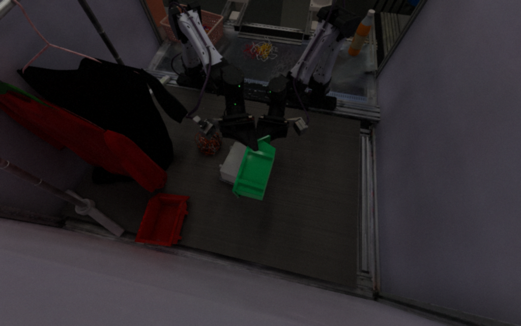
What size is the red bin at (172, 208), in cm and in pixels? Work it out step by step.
Physical size: about 18.4 cm
Edge pixels: (156, 246), (170, 194)
Size in pixels = sqrt((170 - 156)^2 + (246 - 194)^2) = 54 px
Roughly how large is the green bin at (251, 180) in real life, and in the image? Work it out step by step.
Physical size: about 17.7 cm
Edge pixels: (246, 196), (264, 136)
Size in pixels = sqrt((264 - 246)^2 + (196 - 136)^2) = 63 px
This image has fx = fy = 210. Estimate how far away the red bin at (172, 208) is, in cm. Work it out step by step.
Distance = focal length * physical size / size in pixels = 210 * 18.4 / 54 = 71.6 cm
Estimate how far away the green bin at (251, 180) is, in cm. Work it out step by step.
Distance = focal length * physical size / size in pixels = 210 * 17.7 / 63 = 59.0 cm
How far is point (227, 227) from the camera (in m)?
0.762
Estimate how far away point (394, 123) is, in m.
0.851
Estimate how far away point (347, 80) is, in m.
1.085
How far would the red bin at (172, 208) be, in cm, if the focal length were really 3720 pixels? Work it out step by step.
Distance = focal length * physical size / size in pixels = 3720 * 18.4 / 54 = 1267.6 cm
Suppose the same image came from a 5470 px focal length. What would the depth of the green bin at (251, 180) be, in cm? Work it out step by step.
Distance = focal length * physical size / size in pixels = 5470 * 17.7 / 63 = 1536.8 cm
